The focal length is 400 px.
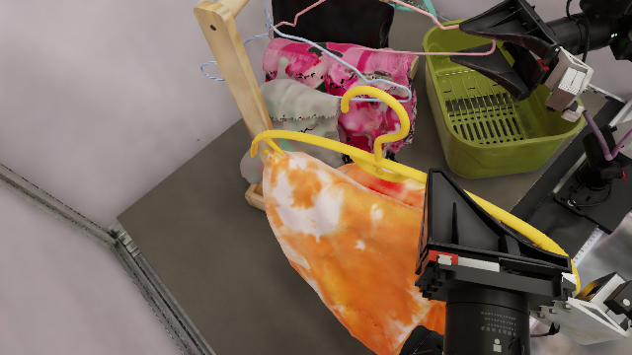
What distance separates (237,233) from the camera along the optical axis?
96.7cm

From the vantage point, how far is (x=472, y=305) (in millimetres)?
275

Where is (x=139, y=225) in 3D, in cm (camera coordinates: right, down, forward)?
(-45.2, 12.3, 101.6)

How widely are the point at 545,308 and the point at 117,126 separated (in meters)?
0.872

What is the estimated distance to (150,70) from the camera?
85.5 cm

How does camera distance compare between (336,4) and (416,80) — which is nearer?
(336,4)

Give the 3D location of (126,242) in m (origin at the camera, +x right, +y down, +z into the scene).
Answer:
(-0.483, 0.165, 1.010)

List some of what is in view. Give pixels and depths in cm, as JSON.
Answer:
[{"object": "wooden clothes rack", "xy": [251, 105], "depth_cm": 60.7}, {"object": "green plastic basket", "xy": [443, 77], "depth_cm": 111.1}, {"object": "yellow hanger", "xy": [400, 175], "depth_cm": 36.4}]

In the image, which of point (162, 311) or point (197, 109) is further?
point (197, 109)

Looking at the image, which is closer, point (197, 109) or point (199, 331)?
point (199, 331)

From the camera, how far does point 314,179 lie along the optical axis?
45.5 cm

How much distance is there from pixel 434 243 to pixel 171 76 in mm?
789

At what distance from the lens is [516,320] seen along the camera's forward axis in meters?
0.266

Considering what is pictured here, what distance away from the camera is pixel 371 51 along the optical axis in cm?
67.8

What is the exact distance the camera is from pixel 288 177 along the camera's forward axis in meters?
0.469

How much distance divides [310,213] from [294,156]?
0.236ft

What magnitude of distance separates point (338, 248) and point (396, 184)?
112 mm

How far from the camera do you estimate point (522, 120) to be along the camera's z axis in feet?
3.301
